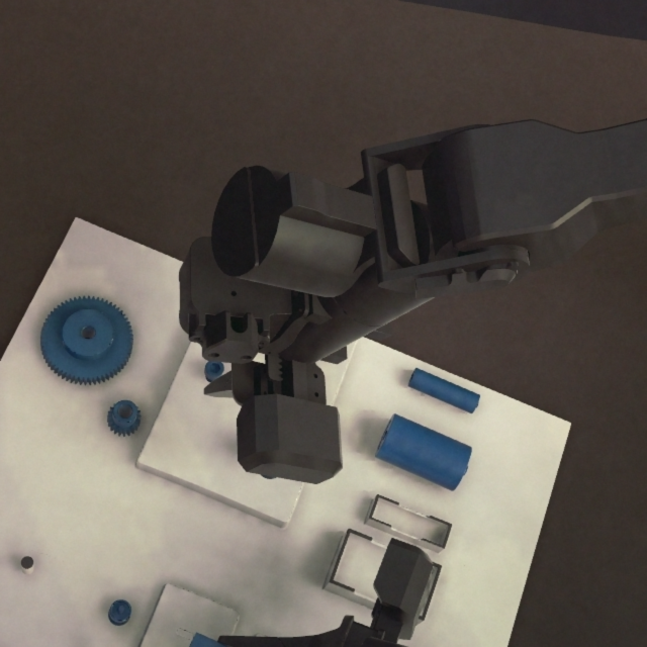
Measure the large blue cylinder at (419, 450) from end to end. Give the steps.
Actual size ≈ 6.1 cm
Opposite edges: (383, 434), (466, 471)
Size in the image = sqrt((466 - 383)^2 + (471 - 434)^2) = 91 px
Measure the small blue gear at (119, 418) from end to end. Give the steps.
Actual size ≈ 2.2 cm
Opposite edges: (107, 418), (140, 418)
Size in the image = 140 - 107 = 33 px
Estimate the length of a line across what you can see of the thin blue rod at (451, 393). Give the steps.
Actual size ≈ 5.1 cm
Opposite edges: (411, 376), (477, 405)
Size in the image = sqrt((477 - 411)^2 + (405 - 376)^2) = 72 px
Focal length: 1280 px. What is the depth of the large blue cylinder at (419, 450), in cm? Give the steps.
Depth = focal length * actual size / size in the image = 1280 * 6.1 / 91 = 85.8 cm
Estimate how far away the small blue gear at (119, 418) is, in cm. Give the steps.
Depth = focal length * actual size / size in the image = 1280 * 2.2 / 33 = 85.3 cm
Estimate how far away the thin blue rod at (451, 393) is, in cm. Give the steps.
Depth = focal length * actual size / size in the image = 1280 * 5.1 / 72 = 90.7 cm
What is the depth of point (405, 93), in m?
1.012
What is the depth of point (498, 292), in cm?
95.6
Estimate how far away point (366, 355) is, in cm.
90.7
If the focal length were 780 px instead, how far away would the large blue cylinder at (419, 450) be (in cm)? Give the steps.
Depth = focal length * actual size / size in the image = 780 * 6.1 / 91 = 52.3 cm
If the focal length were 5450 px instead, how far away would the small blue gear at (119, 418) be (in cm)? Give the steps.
Depth = focal length * actual size / size in the image = 5450 * 2.2 / 33 = 363.3 cm
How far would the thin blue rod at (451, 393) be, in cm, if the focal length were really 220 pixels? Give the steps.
Depth = focal length * actual size / size in the image = 220 * 5.1 / 72 = 15.6 cm
